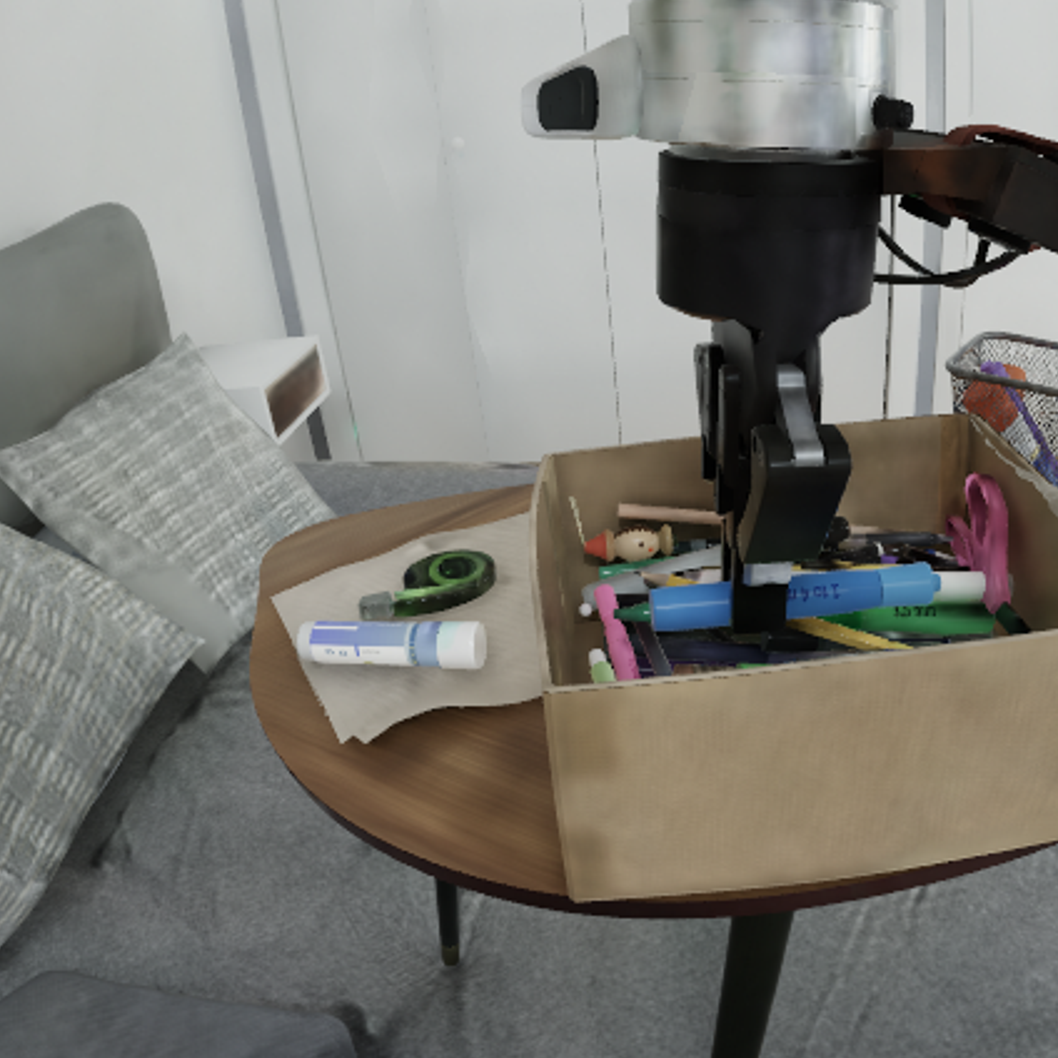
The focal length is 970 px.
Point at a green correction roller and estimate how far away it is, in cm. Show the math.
Location: (470, 575)
Edge pixels: (394, 593), (496, 568)
Size in pixels = sqrt((496 - 394)**2 + (593 - 568)**2) = 105 px
Real size ~ 6.3 cm
Depth = focal length * real size / size in pixels = 970 * 6.3 / 105 = 58.2 cm
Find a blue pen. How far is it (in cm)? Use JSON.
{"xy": [837, 595], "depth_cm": 37.3}
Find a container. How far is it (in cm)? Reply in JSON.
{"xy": [1049, 393], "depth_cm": 48.7}
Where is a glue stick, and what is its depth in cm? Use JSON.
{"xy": [360, 640], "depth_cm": 49.6}
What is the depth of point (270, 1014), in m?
0.788
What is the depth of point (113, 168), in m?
1.725
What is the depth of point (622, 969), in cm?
85.8
